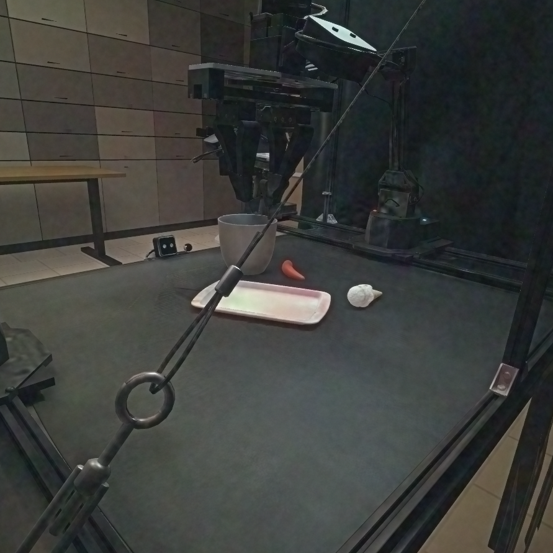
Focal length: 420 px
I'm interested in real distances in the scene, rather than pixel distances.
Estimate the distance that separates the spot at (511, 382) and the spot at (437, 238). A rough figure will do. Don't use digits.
Seventy-seven centimetres.

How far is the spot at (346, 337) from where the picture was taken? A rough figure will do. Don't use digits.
Sixty-two centimetres.

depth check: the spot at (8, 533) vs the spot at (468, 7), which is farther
The spot at (468, 7).

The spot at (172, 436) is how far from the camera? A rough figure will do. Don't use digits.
Forty centimetres.

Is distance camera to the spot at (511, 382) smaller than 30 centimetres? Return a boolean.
False

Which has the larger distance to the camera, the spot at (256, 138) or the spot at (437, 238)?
The spot at (437, 238).

